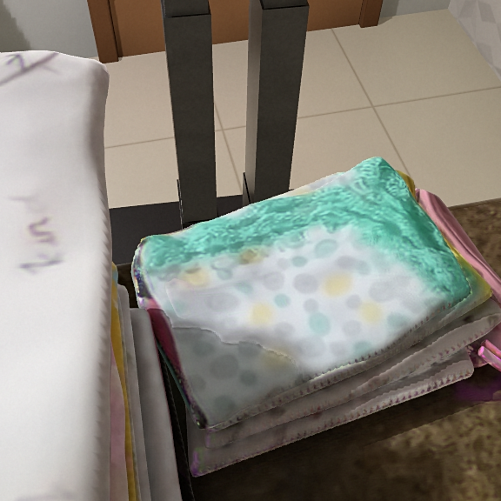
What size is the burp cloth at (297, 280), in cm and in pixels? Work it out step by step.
True span ≈ 15.8 cm
Edges: (156, 342), (434, 221)
Span in the image = √((434 - 156)² + (342 - 221)²) = 303 px
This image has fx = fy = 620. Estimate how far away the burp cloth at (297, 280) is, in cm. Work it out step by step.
Depth = focal length × true span / span in the image = 620 × 15.8 / 303 = 32.3 cm
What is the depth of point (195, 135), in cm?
70.7
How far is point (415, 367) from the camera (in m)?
0.31
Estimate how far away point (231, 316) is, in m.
0.31
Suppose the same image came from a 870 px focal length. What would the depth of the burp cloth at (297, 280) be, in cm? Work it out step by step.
Depth = focal length × true span / span in the image = 870 × 15.8 / 303 = 45.4 cm
